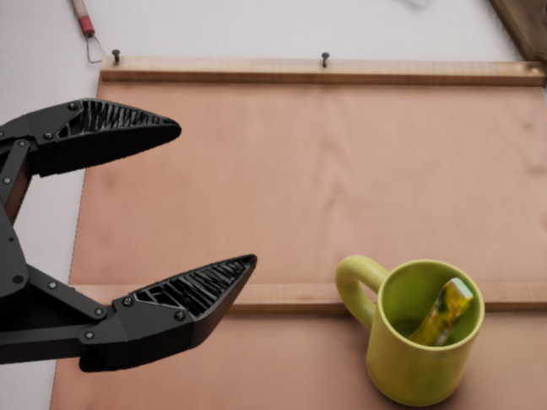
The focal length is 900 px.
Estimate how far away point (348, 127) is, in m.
0.897
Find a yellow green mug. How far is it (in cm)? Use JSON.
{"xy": [430, 376], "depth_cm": 66.6}
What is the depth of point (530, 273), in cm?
79.7
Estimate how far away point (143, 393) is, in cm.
70.6
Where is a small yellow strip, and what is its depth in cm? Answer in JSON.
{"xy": [456, 292], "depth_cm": 67.2}
